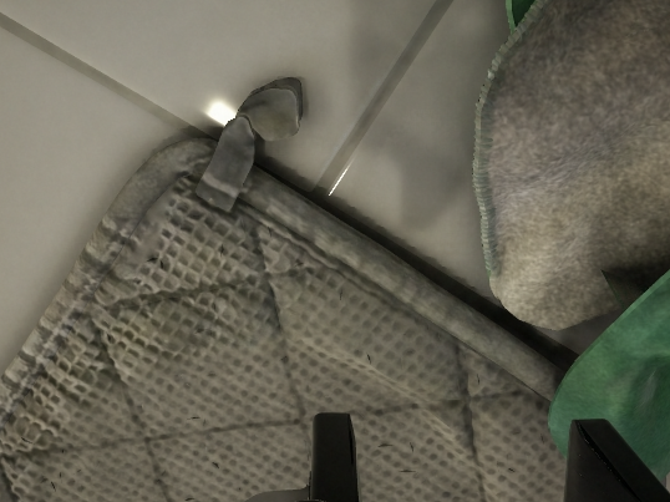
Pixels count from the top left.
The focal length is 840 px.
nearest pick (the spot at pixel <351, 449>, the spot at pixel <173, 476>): the spot at pixel <351, 449>
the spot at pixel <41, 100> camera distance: 8.7 inches
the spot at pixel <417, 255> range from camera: 9.2 inches
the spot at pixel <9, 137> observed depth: 8.9 inches
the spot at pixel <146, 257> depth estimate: 8.9 inches
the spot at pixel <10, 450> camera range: 10.2 inches
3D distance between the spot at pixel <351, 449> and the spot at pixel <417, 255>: 3.8 inches
